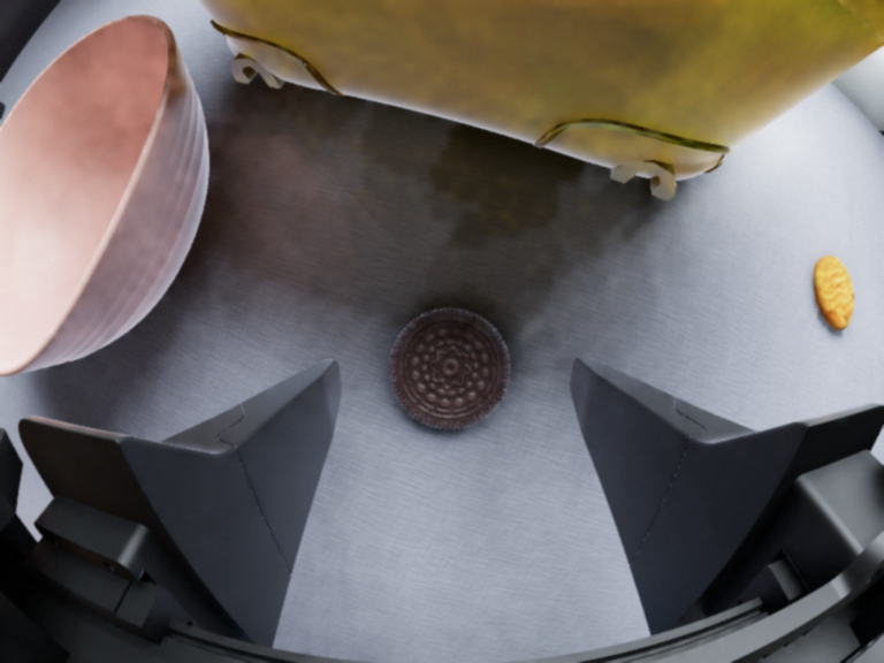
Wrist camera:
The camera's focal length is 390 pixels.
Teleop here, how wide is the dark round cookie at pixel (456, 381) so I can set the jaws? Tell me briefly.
Maybe 43 mm.

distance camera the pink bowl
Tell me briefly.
147 mm.

